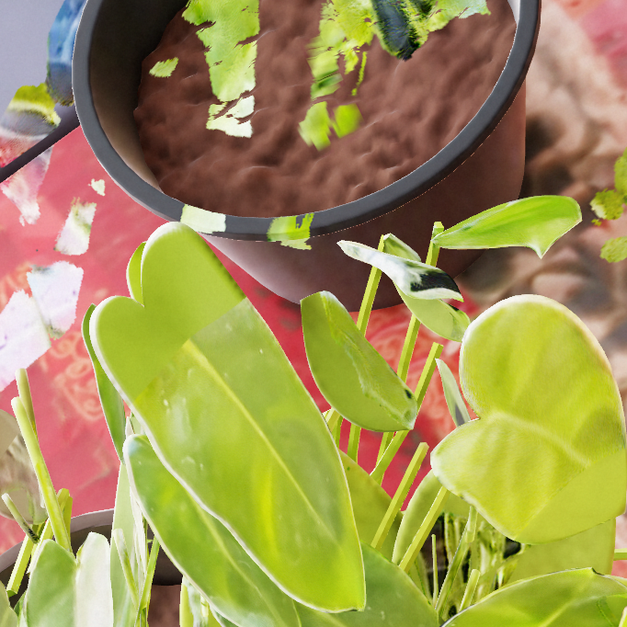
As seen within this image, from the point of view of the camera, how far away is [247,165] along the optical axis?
4.018 feet

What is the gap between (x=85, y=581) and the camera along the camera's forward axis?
2.958ft

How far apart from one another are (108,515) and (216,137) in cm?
19.2

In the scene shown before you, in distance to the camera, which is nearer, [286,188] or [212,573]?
[212,573]

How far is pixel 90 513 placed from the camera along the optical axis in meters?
1.108

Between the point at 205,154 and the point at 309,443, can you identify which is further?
the point at 205,154

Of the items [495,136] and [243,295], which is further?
[495,136]

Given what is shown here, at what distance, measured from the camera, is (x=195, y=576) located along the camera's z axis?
0.869 m

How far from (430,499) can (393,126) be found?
0.283 meters

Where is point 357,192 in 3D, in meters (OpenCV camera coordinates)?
(0.016, -0.045, 1.202)

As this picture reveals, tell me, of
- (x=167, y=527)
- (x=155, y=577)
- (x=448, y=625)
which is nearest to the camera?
(x=448, y=625)

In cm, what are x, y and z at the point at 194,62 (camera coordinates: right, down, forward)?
(-4.6, -9.7, 125.9)

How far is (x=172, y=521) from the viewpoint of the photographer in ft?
2.855

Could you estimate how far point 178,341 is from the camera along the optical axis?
2.797ft

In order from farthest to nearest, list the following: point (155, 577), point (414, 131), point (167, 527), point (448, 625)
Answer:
point (414, 131), point (155, 577), point (167, 527), point (448, 625)

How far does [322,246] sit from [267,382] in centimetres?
36.6

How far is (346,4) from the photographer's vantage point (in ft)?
4.117

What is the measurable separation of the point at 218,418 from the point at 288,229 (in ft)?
1.066

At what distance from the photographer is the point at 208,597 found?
86.8 centimetres

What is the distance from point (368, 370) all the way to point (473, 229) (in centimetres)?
6.1

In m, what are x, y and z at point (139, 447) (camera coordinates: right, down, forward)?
(-0.047, 0.036, 0.870)

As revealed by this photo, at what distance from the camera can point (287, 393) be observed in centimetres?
82.2

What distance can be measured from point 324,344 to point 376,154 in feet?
1.007
